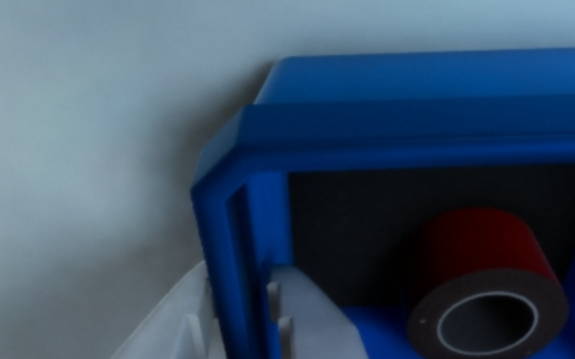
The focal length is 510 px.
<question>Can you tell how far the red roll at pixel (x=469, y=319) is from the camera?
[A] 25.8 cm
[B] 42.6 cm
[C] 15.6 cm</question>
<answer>[C]</answer>
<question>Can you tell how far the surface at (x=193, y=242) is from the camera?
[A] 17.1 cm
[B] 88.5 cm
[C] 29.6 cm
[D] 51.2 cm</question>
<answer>[A]</answer>
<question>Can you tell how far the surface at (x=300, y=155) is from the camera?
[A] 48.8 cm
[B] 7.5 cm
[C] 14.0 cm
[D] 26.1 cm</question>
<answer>[B]</answer>
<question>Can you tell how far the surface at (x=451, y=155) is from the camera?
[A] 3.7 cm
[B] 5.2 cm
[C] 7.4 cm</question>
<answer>[C]</answer>
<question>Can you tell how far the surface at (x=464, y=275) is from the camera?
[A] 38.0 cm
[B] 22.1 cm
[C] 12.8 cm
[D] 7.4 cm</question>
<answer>[C]</answer>
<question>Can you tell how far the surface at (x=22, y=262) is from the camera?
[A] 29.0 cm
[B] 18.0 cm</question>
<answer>[B]</answer>
